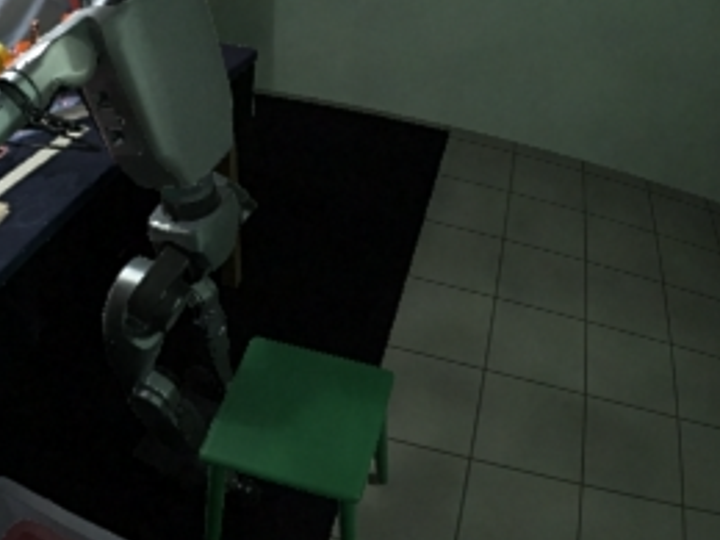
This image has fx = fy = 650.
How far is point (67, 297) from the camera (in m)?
1.053
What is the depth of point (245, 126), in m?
1.467
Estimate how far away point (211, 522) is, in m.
1.195
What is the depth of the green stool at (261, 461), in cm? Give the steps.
True size ~ 27.7 cm
Opposite edges: (202, 447), (365, 488)
Size in pixels = sqrt((365 - 202)**2 + (488 - 447)**2) = 168 px
Distance = focal length * true size / size in pixels = 650 * 27.7 / 168 = 107.2 cm
